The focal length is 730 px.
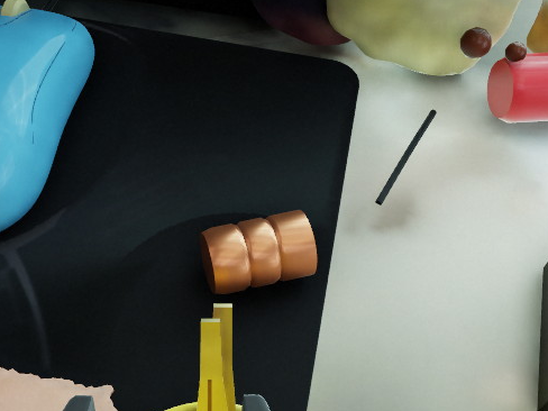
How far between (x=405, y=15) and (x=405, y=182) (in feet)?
0.211

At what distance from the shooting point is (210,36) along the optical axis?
32.3cm

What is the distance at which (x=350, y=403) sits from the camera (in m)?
0.225

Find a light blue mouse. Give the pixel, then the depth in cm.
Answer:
[7, 62], 24.9 cm

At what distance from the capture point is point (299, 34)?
0.309m

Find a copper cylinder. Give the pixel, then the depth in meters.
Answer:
[271,259], 0.229 meters

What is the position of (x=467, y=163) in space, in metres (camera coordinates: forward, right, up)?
(0.290, 0.074, 0.016)

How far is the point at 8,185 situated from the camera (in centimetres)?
23.6

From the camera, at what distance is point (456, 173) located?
11.26 inches

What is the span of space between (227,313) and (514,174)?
0.186 metres

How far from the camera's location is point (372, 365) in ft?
0.768

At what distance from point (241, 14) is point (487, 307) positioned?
162 mm

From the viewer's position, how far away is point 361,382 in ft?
0.755

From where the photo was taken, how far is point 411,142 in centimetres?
29.3

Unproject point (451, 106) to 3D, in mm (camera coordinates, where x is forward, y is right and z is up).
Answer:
(308, 72, 40)

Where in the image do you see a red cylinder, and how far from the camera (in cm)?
(537,88), 28.0 cm
